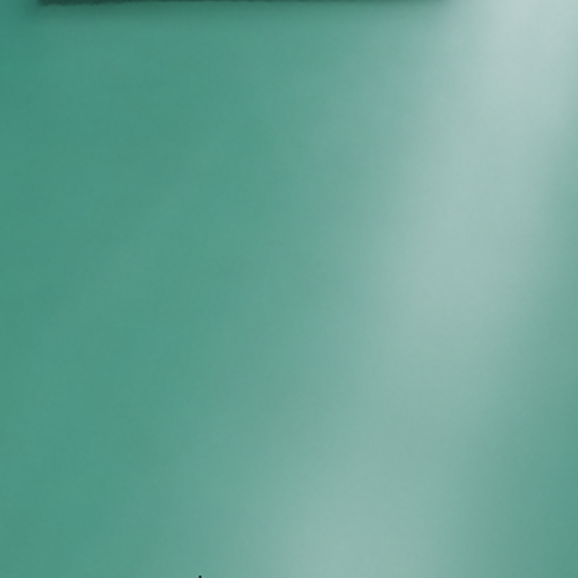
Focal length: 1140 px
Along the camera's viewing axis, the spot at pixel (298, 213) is 11 cm out.
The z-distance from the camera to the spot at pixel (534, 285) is 10 cm.
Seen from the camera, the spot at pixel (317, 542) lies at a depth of 8 cm.
